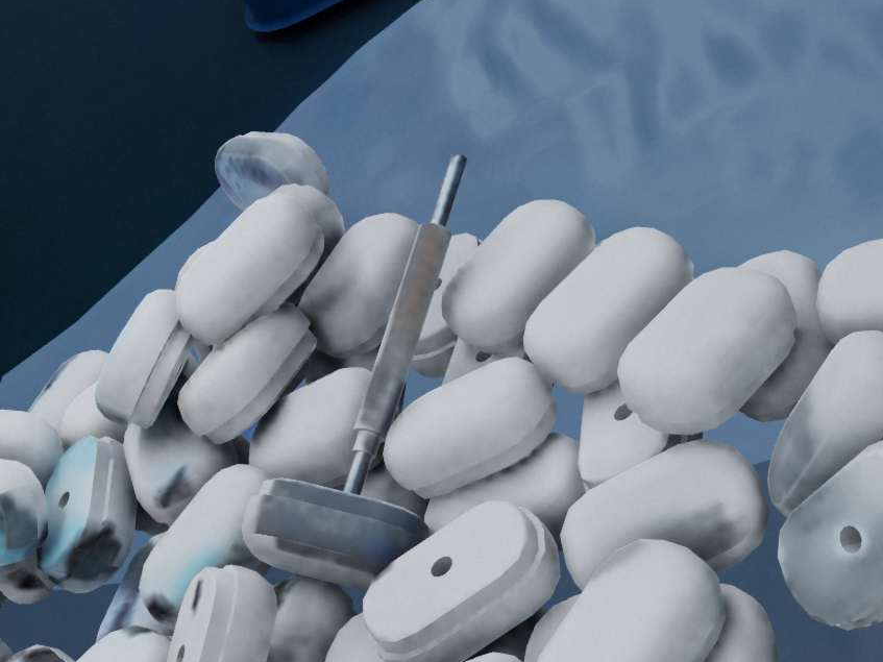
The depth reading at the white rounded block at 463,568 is 0.291 metres.
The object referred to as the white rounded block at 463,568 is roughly 0.033 metres long.
